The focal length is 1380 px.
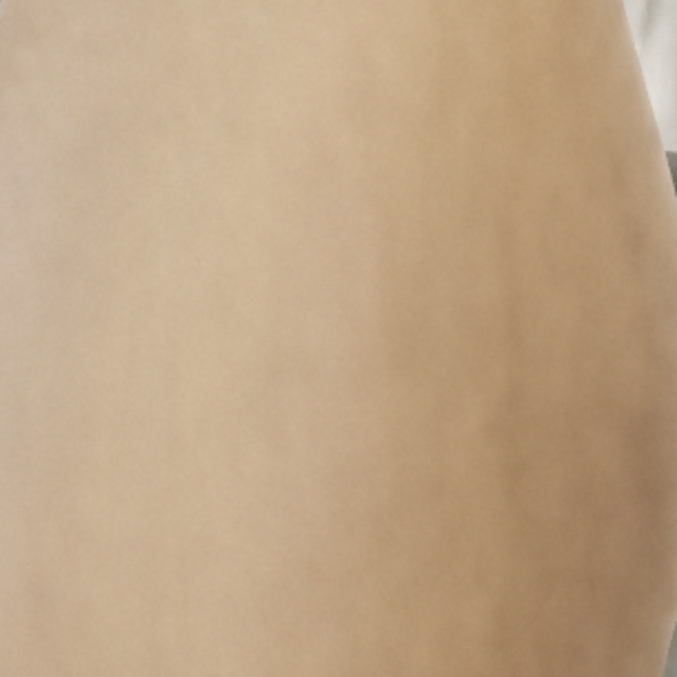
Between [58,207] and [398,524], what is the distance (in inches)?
1.18

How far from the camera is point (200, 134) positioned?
0.086 meters

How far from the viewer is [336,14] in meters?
0.086

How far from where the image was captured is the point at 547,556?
9.4cm

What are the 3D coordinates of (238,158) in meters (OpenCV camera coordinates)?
(-0.006, -0.011, 0.086)

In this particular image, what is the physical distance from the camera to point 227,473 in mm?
87

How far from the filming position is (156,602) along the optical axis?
0.087 meters

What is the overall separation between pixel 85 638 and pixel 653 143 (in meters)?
0.053

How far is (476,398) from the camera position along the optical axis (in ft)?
0.293

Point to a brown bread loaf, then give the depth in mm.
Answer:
(374, 127), 86 mm

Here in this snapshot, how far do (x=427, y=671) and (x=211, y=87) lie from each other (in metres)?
0.040

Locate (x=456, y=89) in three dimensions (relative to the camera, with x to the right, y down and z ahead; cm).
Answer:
(0.7, -1.6, 8.8)

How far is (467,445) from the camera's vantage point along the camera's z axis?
0.089 metres

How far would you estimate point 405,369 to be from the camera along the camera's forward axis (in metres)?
0.087
